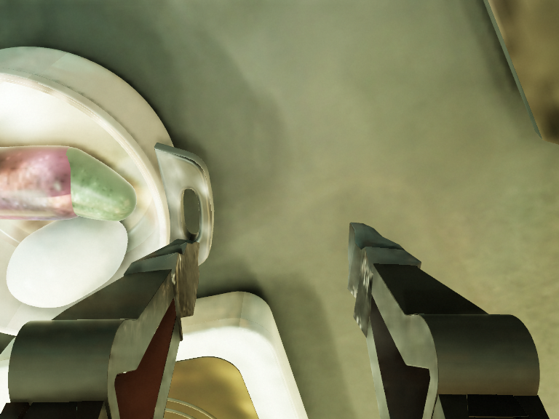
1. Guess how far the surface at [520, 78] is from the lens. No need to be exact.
0.21 m.
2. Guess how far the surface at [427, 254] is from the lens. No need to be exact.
0.28 m.
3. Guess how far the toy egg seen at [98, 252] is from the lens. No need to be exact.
0.25 m.
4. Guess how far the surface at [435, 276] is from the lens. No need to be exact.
0.29 m.
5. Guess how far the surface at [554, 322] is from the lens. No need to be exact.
0.30 m.
